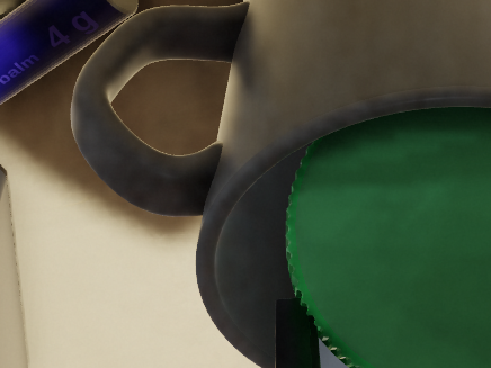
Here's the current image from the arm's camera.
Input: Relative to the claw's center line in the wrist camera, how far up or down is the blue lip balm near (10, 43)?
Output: up: 4.9 centimeters
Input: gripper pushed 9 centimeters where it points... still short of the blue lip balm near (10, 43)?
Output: nope
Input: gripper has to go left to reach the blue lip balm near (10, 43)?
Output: yep
